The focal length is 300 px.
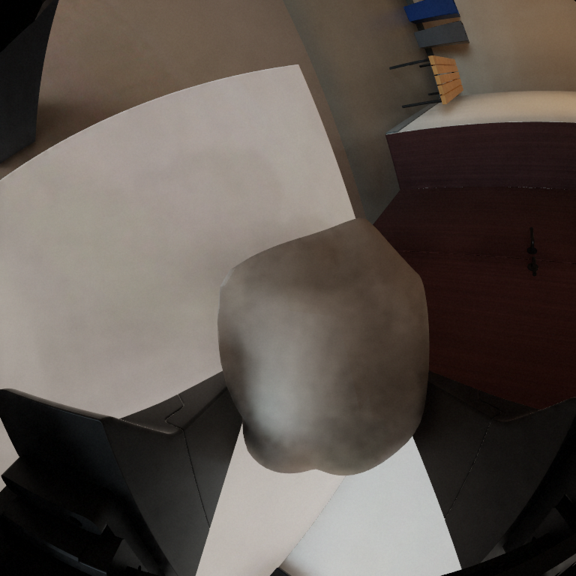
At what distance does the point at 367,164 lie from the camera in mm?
1776

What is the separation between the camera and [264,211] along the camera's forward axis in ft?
0.59

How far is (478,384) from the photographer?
2.481ft

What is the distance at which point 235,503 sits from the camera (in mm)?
181

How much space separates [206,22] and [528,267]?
168.8 cm

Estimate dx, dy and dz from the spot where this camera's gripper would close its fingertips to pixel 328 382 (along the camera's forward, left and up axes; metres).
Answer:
(-0.045, 0.004, 0.014)

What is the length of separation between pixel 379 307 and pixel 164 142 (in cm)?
12.6

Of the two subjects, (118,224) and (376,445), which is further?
(118,224)

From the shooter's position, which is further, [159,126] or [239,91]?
[239,91]

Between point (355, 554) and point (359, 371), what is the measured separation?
323mm

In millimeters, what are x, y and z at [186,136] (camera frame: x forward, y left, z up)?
(134, 52, 78)

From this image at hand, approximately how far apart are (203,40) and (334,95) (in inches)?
34.24

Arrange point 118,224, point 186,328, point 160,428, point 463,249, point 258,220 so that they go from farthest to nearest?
point 463,249
point 258,220
point 186,328
point 118,224
point 160,428

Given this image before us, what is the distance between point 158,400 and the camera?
0.14 meters

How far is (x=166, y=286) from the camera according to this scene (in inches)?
5.38

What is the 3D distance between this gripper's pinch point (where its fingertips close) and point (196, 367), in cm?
8.0

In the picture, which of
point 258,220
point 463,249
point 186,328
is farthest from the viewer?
point 463,249

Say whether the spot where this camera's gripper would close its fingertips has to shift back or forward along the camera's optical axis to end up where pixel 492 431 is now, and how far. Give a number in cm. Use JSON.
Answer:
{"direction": "back", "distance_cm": 5.5}

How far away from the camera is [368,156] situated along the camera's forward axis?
1779 mm

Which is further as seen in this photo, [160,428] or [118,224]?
[118,224]

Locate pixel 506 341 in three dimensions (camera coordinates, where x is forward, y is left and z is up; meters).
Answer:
(0.817, -0.746, -0.183)

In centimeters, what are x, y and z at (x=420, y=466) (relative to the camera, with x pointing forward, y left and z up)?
(28.6, -15.7, -21.2)

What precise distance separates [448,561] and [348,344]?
329 millimetres

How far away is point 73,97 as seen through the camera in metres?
0.57

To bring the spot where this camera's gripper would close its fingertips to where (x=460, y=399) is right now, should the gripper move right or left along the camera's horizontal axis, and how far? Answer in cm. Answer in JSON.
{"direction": "right", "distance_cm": 3.2}

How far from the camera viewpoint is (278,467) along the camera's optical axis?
0.247 feet

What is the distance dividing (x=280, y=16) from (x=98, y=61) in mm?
1019
